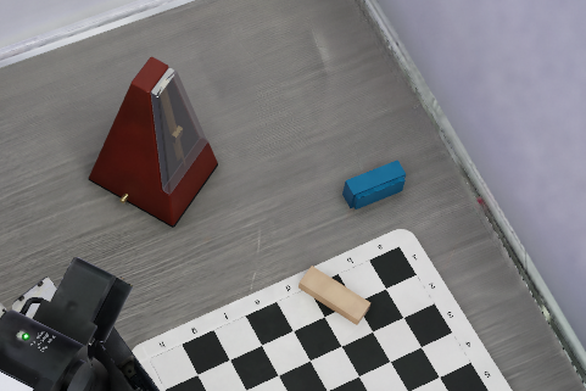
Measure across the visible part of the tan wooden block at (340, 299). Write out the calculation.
Physical size ≈ 7.6 cm
Endpoints: (303, 275), (365, 315)
Size in the image = √((365 − 303)² + (315 − 275)²) = 74 px
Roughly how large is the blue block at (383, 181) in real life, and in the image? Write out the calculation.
Physical size ≈ 7.0 cm
Endpoints: (345, 197), (405, 173)
Size in the image = √((405 − 345)² + (197 − 173)²) = 65 px
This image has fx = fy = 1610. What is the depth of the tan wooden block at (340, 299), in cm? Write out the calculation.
Distance from the camera = focal length × physical size / size in the image = 1610 × 7.6 / 74 = 165.4 cm
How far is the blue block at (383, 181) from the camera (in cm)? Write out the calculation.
Distance from the camera = focal length × physical size / size in the image = 1610 × 7.0 / 65 = 173.4 cm
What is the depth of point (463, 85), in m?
1.785
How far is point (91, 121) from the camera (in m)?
1.781
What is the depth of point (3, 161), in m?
1.753
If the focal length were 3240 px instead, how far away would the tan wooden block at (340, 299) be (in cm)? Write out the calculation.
Distance from the camera = focal length × physical size / size in the image = 3240 × 7.6 / 74 = 332.8 cm
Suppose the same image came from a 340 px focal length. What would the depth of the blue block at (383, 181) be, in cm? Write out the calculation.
Distance from the camera = focal length × physical size / size in the image = 340 × 7.0 / 65 = 36.6 cm
